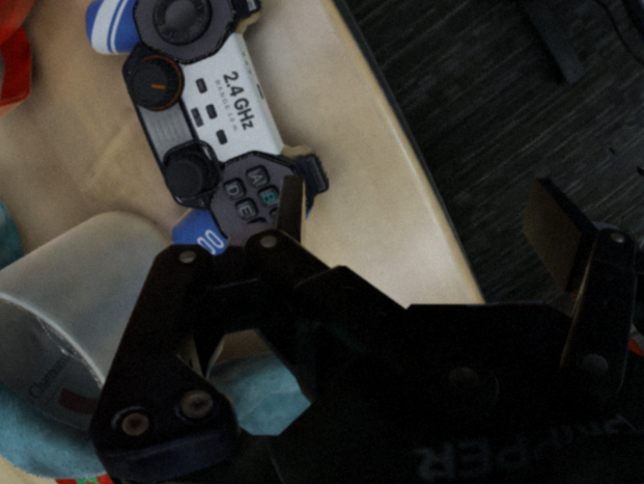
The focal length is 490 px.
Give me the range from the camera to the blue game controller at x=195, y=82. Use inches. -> Roughly 8.0 in
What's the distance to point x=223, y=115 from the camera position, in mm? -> Roughly 210 mm
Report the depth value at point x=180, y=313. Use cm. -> Roughly 9.1 cm
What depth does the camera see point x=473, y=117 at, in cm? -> Roughly 116.7 cm
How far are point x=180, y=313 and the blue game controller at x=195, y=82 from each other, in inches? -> Roughly 5.6 in
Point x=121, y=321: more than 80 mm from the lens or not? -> Yes
